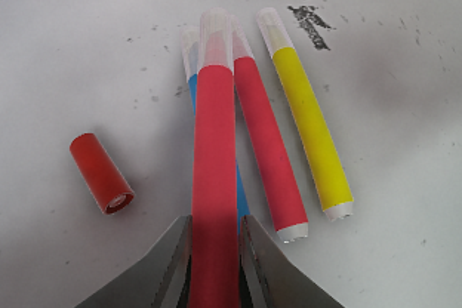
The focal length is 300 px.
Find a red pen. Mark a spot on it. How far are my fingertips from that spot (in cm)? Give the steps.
Where the fingertips would meet: at (214, 233), depth ≈ 9.6 cm
Red pen: at (209, 225), depth ≈ 8.9 cm
Ahead = object depth - fingertip depth = 8.9 - 9.6 = -0.7 cm
Right of the fingertips ≈ -0.1 cm
Down from the fingertips ≈ -0.4 cm
Straight-line distance = sqrt(ahead^2 + right^2 + down^2) = sqrt((-0.7)^2 + (-0.1)^2 + (-0.4)^2) = 0.8 cm
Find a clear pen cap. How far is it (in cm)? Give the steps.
Position in the image: (212, 21)
Edges: (198, 40), (232, 40)
Size in pixels = 232 - 198 = 34 px
Real size ≈ 1.4 cm
Distance from the camera = focal length * real size / size in pixels = 300 * 1.4 / 34 = 12.4 cm
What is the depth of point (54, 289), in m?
0.12
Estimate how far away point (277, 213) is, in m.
0.13
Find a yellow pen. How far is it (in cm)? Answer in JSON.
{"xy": [292, 76], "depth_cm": 15.5}
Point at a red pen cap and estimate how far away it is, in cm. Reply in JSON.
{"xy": [117, 191], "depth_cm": 12.4}
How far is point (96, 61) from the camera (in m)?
0.17
